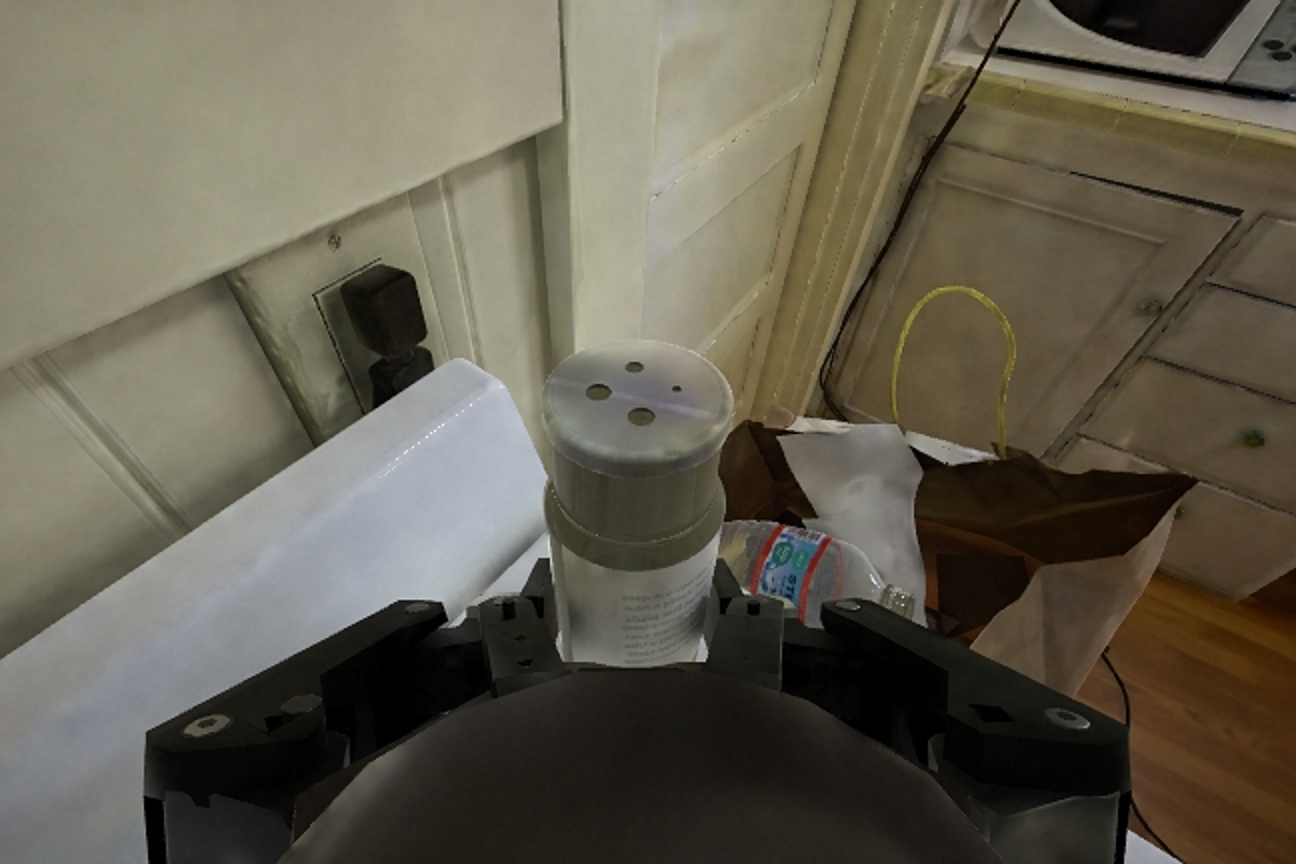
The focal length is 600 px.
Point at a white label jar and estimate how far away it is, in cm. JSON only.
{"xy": [661, 499], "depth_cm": 11.6}
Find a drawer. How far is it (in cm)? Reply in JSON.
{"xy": [1227, 327], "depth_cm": 104.0}
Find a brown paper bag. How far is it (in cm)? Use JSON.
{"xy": [1053, 591], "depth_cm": 39.5}
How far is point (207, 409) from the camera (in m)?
0.227
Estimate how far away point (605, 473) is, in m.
0.110
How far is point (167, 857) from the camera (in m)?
0.082
